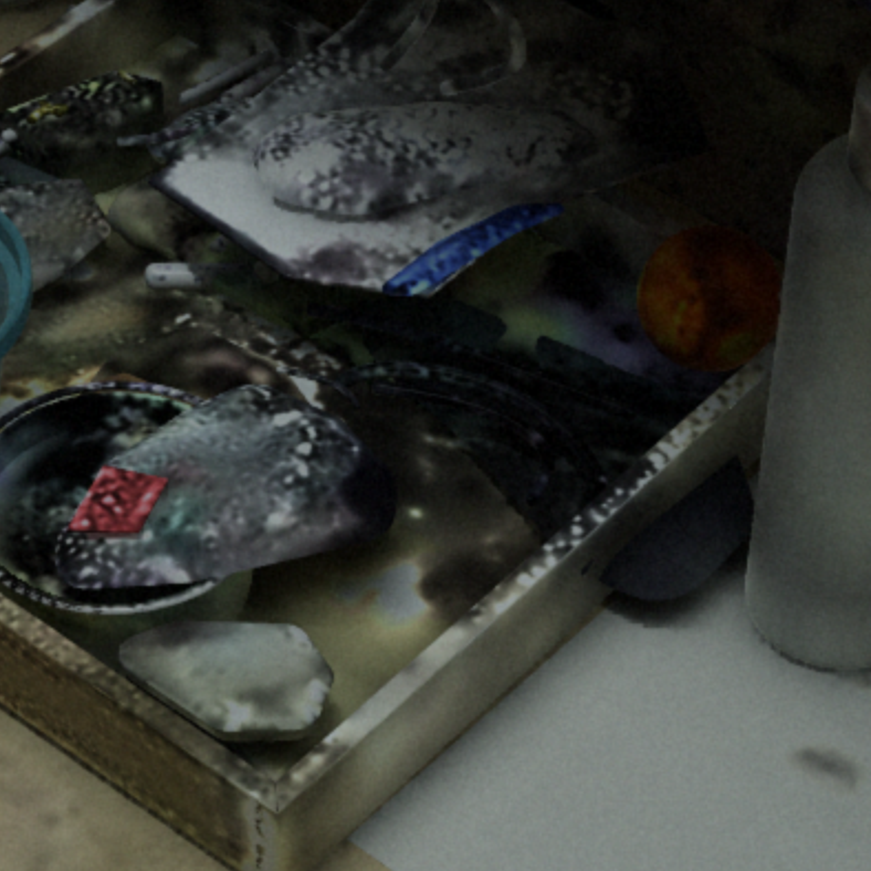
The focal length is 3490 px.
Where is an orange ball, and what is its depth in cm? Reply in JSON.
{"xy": [699, 321], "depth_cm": 97.6}
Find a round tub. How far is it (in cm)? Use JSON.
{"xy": [54, 487], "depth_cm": 93.1}
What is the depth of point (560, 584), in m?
0.917
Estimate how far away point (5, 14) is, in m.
1.117
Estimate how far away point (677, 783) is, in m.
0.904
